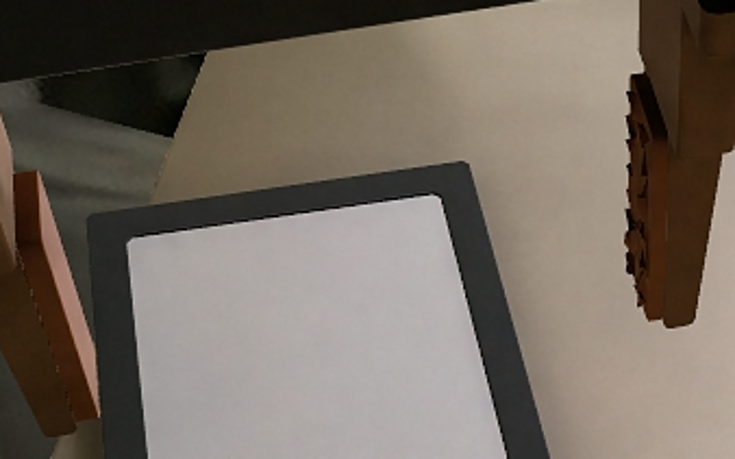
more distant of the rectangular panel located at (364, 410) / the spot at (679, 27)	The rectangular panel located at (364, 410).
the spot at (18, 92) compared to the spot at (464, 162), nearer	The spot at (464, 162).
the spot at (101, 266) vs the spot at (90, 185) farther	The spot at (90, 185).
